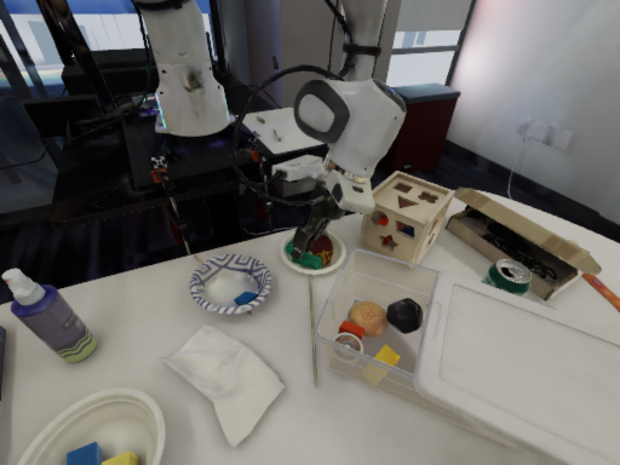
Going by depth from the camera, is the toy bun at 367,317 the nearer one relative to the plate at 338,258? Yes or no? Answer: Yes
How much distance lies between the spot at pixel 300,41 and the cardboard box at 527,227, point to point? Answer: 53.8 in
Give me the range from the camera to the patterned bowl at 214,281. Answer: 23.6 in
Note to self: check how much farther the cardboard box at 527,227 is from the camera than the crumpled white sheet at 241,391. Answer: 6.6 in
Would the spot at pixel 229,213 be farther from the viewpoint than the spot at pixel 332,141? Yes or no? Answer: Yes
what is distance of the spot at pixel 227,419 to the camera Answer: 15.9 in
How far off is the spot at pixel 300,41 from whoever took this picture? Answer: 58.0 in
